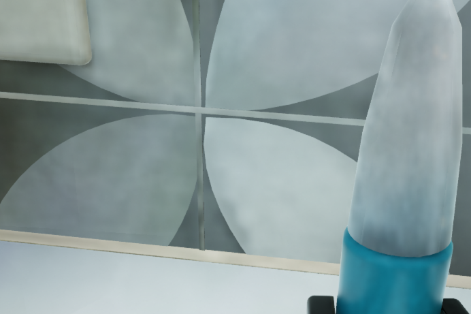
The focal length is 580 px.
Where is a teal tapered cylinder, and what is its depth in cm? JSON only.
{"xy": [407, 122], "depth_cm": 12.0}
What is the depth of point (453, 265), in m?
0.24
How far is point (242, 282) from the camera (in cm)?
23.5
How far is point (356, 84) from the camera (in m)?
0.21
